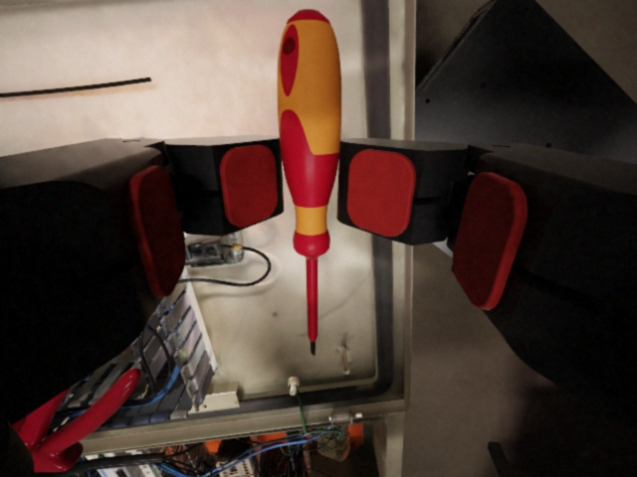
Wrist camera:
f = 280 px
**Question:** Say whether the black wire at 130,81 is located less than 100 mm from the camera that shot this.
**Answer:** nope

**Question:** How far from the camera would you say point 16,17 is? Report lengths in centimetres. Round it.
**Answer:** approx. 16 cm

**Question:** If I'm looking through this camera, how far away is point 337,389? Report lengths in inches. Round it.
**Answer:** approx. 11 in

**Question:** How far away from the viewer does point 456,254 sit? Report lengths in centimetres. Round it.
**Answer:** approx. 9 cm

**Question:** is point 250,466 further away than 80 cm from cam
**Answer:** nope

